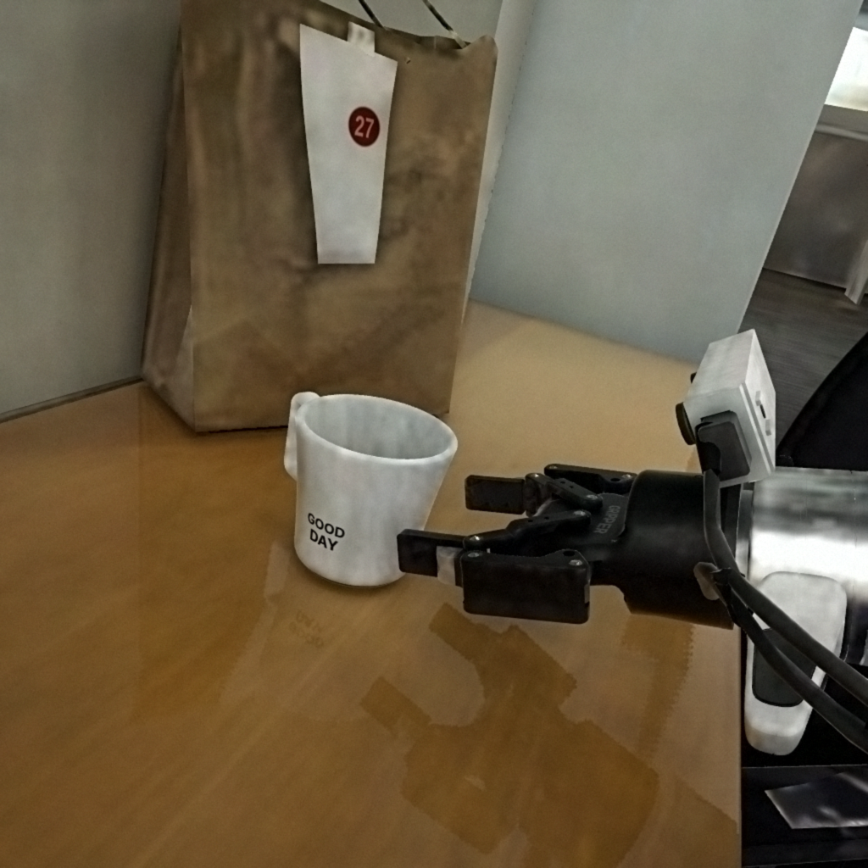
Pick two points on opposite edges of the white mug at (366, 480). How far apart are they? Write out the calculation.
True size: about 12.1 cm
Edges: (353, 587), (377, 397)
Apparent size = sqrt((377 - 353)^2 + (587 - 397)^2) = 192 px
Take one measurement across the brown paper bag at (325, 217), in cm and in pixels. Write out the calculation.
True size: about 26.4 cm
Edges: (159, 199), (472, 234)
Apparent size = sqrt((472 - 159)^2 + (234 - 199)^2) = 315 px
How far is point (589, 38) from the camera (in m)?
1.12
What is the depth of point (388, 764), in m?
0.31
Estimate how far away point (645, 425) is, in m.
0.83
